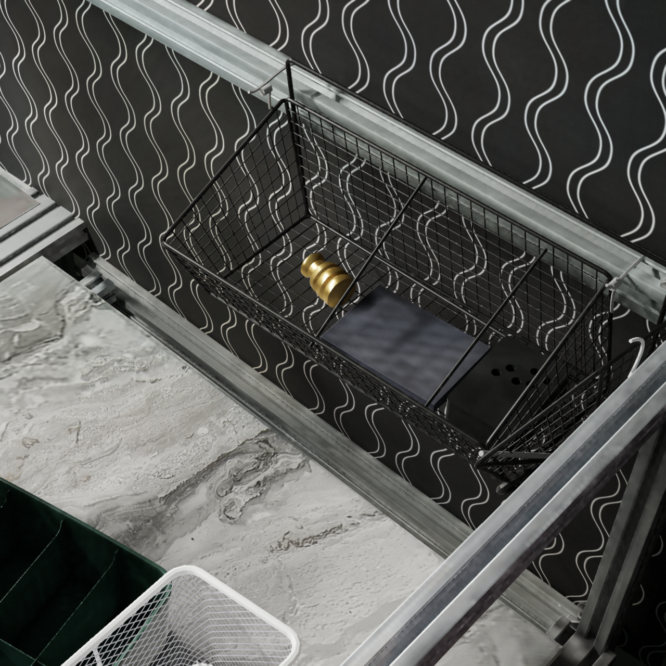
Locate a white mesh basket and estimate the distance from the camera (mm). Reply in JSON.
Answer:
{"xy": [253, 608], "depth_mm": 686}

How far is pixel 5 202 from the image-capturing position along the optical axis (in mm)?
1503

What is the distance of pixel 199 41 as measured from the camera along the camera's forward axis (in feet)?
3.50

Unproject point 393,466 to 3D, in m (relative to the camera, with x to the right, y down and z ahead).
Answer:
(0.061, 0.134, 1.317)

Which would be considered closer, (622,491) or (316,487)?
(622,491)

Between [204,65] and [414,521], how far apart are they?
0.49 metres

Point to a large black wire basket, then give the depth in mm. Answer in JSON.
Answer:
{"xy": [295, 140], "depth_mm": 1046}

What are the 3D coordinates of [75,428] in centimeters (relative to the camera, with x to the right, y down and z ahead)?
(-25.3, 9.4, 129.3)

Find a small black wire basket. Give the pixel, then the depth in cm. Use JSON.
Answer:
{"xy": [529, 466], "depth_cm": 88.7}

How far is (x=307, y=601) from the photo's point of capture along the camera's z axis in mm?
1168

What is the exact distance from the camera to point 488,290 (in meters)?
1.05

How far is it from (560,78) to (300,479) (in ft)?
1.74

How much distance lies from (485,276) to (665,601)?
1.108 feet

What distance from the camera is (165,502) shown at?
48.68 inches

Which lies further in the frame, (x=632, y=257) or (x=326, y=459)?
(x=326, y=459)

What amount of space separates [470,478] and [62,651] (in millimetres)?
401

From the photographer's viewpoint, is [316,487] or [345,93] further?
[316,487]

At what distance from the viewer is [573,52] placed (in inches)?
33.38

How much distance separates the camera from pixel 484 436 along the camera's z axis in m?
0.93

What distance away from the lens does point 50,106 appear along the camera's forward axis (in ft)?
4.51
